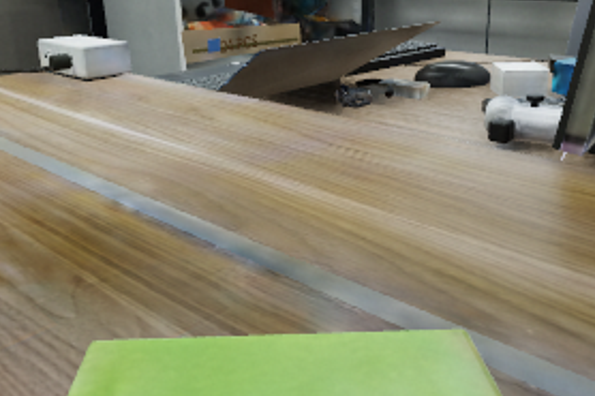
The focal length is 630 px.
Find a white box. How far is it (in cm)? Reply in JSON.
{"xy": [99, 63], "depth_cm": 86.2}
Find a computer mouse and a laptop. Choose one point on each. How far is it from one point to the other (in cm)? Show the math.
Computer mouse: pixel (446, 78), depth ≈ 98.8 cm
Laptop: pixel (277, 61), depth ≈ 82.8 cm
Offset across the image ≈ 26.1 cm
Depth offset = 98.8 − 82.8 = 16.0 cm
Total distance = √(offset across the image² + depth offset²) = √(26.1² + 16.0²) = 30.6 cm
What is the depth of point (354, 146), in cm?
54.5
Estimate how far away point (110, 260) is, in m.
0.359
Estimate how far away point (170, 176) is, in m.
0.488
